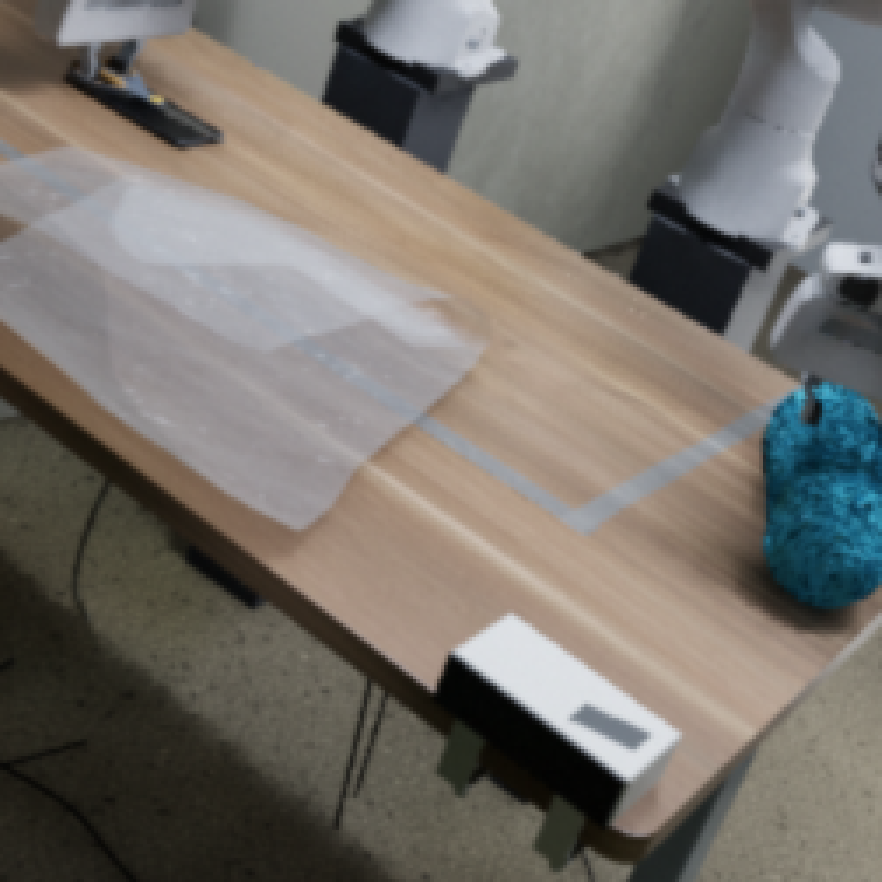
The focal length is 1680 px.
how long is the thing, the small white box
Answer in centimeters. Leave out the unit.
Answer:
14.8
Teleop here, how wide is the small white box so I can set the jaws? Answer in centimeters. Leave out the unit.
Answer:
8.1
Tell me how far into the scene the blue yarn sits, measured from the camera. Answer in centimeters. Leave out the unit.
Answer:
130.7
